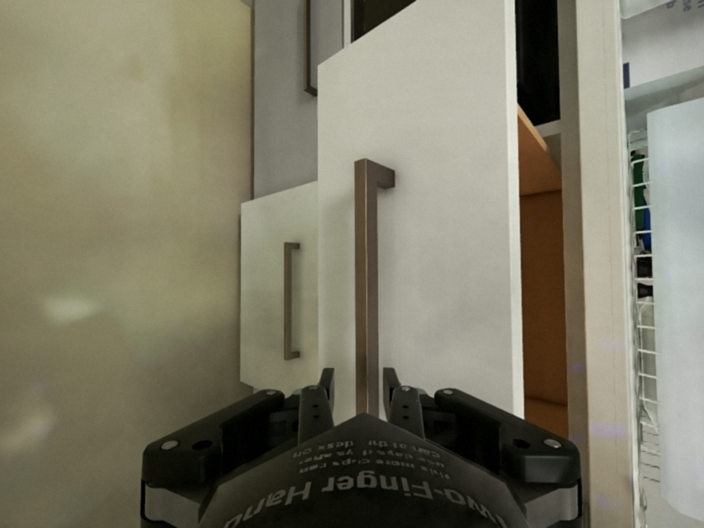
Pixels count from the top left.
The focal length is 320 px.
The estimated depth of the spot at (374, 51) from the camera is 23.7cm.
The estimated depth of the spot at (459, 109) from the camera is 19.1cm.
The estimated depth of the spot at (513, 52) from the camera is 18.3cm.
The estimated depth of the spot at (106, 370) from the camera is 69.4cm.
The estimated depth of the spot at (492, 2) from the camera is 17.9cm.
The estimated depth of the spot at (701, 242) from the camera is 40.7cm.
